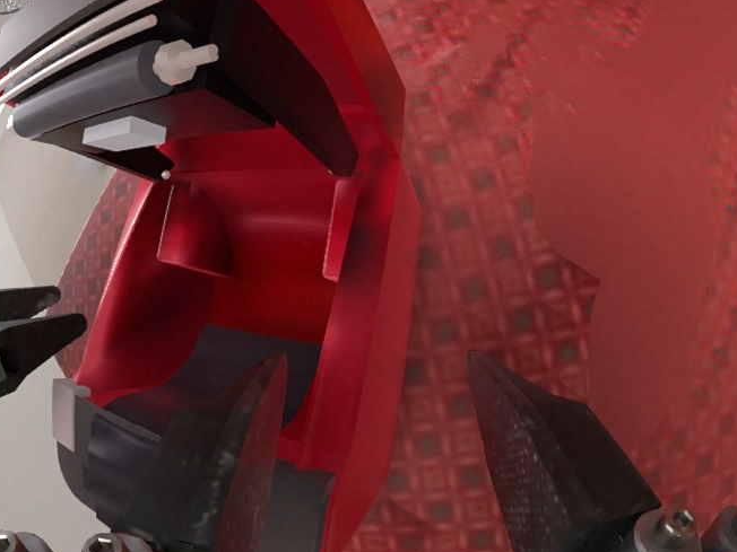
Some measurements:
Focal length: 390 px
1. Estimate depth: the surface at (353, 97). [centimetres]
12 centimetres.
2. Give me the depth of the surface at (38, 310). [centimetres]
12 centimetres.
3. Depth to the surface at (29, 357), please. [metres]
0.09 metres.
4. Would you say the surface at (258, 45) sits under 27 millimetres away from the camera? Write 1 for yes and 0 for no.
0
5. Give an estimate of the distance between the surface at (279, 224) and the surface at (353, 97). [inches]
3 inches.
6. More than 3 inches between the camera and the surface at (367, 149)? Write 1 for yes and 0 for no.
1
